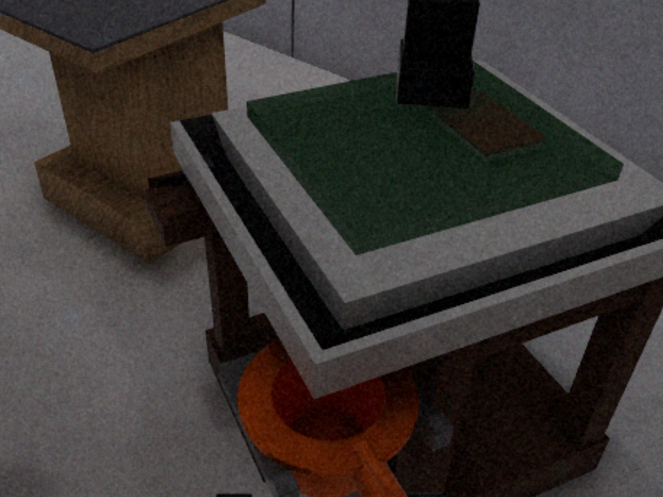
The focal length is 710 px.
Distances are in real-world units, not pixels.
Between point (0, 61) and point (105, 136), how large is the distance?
29.1cm

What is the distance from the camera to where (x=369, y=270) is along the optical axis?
0.211 meters

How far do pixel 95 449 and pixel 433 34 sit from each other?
23.3cm

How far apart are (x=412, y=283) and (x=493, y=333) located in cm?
2.9

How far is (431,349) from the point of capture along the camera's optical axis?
0.661ft

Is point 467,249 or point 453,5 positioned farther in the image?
point 453,5

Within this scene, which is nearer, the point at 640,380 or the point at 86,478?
the point at 86,478

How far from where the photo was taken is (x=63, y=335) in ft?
1.233

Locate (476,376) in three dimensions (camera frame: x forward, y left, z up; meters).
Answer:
(0.333, -0.068, -0.060)

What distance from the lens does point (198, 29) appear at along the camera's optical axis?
37.3cm

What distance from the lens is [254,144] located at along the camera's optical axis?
264 mm

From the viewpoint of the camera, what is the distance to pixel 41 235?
0.441 metres

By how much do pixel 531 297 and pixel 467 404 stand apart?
125 millimetres

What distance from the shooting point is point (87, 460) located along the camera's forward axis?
0.317m

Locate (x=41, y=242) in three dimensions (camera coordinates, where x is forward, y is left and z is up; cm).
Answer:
(43.5, 18.1, 0.4)

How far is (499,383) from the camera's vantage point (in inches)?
13.01

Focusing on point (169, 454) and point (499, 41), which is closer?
point (169, 454)
